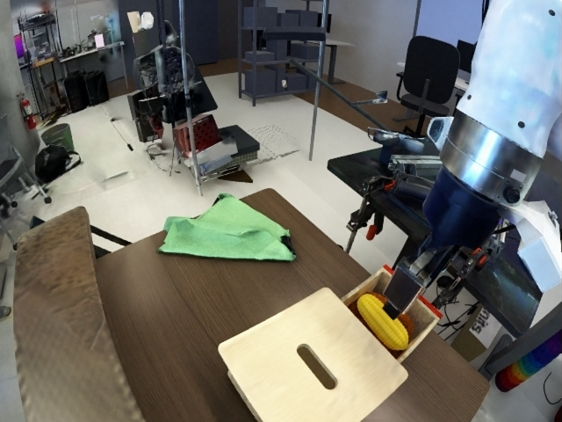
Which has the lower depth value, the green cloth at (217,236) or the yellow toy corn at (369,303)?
The yellow toy corn, by the look of it.

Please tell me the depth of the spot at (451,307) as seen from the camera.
Maybe 115.1 centimeters.

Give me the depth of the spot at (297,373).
Looks like 23.8 centimeters.

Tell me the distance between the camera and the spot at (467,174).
About 16.9 centimeters.

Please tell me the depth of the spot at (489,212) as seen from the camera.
That's 17.2 centimeters.

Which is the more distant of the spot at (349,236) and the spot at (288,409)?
The spot at (349,236).

